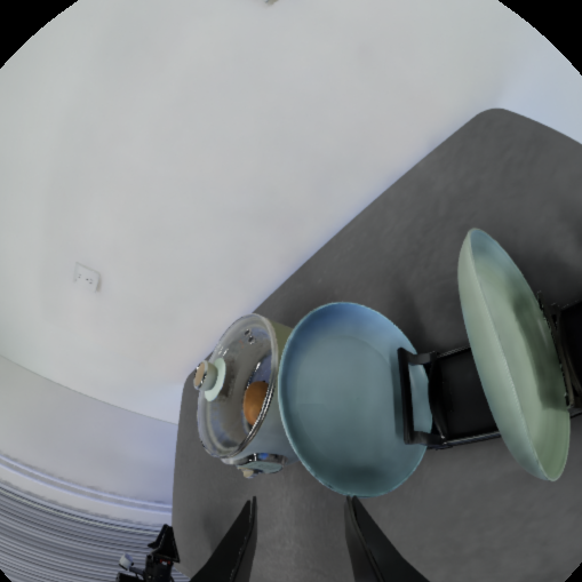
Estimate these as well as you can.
Estimate how far from the lens the clear steamer lid at x=242, y=367 is. Use inches. Digits only.
Answer: 13.3
Tell me the distance from the viewpoint to the black plate rack at x=577, y=343. Use inches. Digits only.
Answer: 5.8
Tell me the distance from the viewpoint to the green plate at x=497, y=344. Use inches. Digits only.
Answer: 3.5
Report the depth value at the surface at x=278, y=94. Use inches. Digits only.
Answer: 15.1
Tell me which of the surface at x=82, y=114 and the surface at x=62, y=484 is more distant from the lens.
Answer: surface at x=62, y=484
Judge whether the surface at x=294, y=181 lies more than 10 in away from the camera.
Answer: Yes.
Estimate depth: the surface at x=100, y=350. Use inches. Digits only.
Answer: 33.2
Let me know the depth of the surface at x=274, y=504. Use inches. Digits only.
Answer: 13.9
